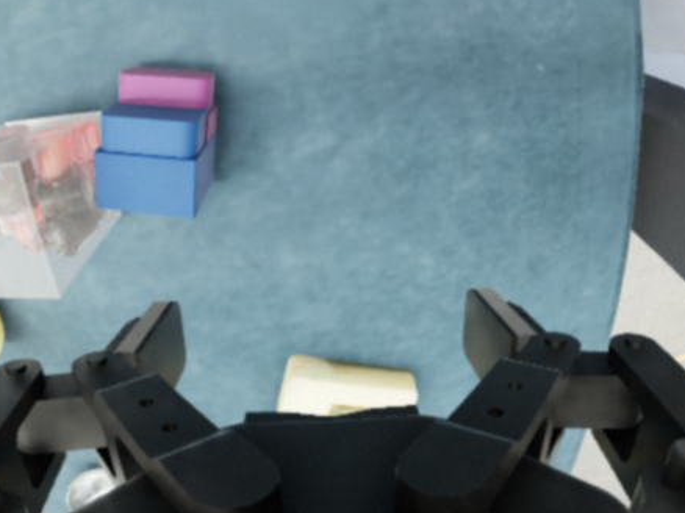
In this wrist-cam shot, is the toy block located at (161,157) on the left or the right side of the fingers? Reply in plain English. The toy block located at (161,157) lies to the gripper's left.
To reach the clear box located at (44,215), how far do I go left or right, up or down, forward or back? Reply in plain English. Relative to the jaws and in their own frame, the clear box located at (44,215) is 149 mm to the left, 11 mm up and 102 mm forward.
Gripper needs to face the spot at pixel (404,10). What's the shift across and up/down? Reply in plain English. The in-plane displacement between the gripper axis and the spot at pixel (404,10) amounts to 56 mm to the right and 130 mm up.
Is the toy block located at (161,157) beyond where the jaws end up after a 250 mm advance along their pointing direction? No.
Find: distance between gripper tips and the spot at pixel (387,274). Reply in plain English. The spot at pixel (387,274) sits 235 mm from the gripper's fingertips.
How far does the arm still need to advance before the fingertips are even with the spot at pixel (404,10)? Reply in plain English. Along the gripper's pointing direction, the spot at pixel (404,10) lies ahead of the fingertips by 175 mm.
